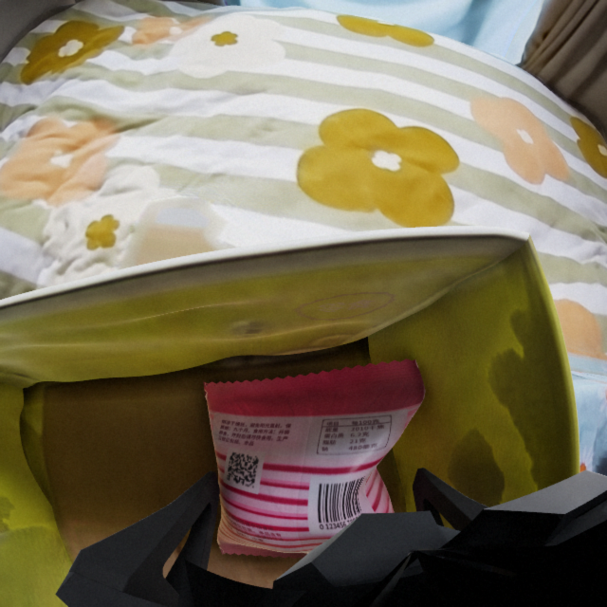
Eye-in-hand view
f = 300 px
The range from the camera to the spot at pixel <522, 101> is 53.4 cm.
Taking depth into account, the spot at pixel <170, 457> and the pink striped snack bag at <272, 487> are 9.0 cm apart.
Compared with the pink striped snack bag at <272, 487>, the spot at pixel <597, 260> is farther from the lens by 32.7 cm.
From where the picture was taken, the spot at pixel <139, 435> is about 16.3 cm away.
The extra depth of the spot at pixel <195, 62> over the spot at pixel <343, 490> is 40.0 cm.
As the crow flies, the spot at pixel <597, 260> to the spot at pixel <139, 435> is 81.7 cm.
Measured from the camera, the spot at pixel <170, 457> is 16.0 cm away.
